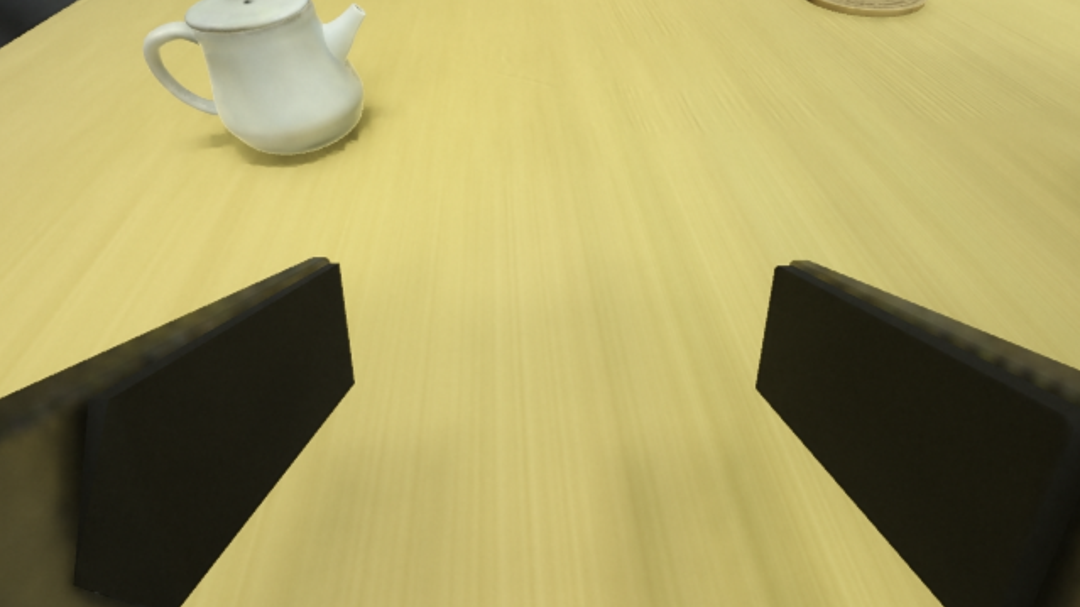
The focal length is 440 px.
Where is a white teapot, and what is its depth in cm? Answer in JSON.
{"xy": [281, 63], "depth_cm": 23.0}
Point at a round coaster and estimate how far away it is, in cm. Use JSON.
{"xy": [872, 2], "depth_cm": 36.4}
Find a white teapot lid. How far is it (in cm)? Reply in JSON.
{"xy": [276, 4], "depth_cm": 22.4}
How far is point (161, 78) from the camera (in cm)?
24.5
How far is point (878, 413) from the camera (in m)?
0.060
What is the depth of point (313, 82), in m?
0.242
